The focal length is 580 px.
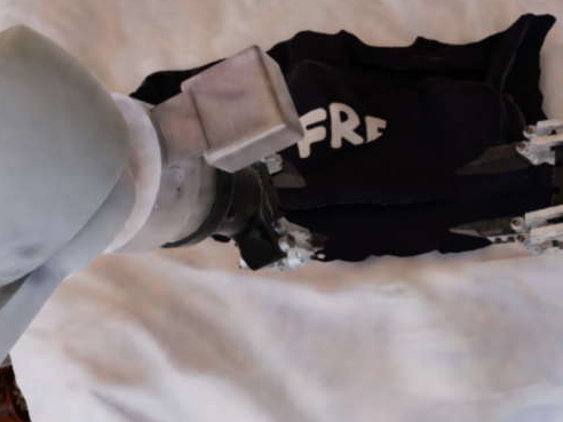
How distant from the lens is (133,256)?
1.829 ft

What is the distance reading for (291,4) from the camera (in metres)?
0.794

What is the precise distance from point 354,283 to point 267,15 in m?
0.414

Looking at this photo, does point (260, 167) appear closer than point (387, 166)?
Yes

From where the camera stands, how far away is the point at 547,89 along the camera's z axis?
670mm

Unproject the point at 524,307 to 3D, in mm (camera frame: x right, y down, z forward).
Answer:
(217, 86, 523)

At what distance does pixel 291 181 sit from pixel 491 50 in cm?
36.5

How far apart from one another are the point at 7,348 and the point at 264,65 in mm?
146

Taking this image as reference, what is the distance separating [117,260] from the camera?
21.68 inches

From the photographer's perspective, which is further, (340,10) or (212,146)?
(340,10)

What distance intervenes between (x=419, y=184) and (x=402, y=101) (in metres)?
0.118

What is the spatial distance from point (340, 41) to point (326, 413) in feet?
1.353

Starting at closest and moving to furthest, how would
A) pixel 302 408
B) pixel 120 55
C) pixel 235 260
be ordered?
pixel 302 408 → pixel 235 260 → pixel 120 55

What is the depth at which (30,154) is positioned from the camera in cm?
18.0

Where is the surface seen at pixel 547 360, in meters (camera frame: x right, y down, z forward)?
(0.227, 0.128, 0.501)

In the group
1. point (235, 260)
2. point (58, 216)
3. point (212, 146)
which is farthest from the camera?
point (235, 260)

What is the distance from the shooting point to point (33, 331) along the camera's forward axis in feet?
1.638

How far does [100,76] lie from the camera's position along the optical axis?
28.34 inches

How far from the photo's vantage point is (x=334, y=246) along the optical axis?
577 millimetres

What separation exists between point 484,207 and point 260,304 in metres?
0.243

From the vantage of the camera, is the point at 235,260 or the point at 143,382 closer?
the point at 143,382

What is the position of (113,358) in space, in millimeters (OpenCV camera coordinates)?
(-138, 122, 478)

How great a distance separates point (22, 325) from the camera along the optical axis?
0.206 meters
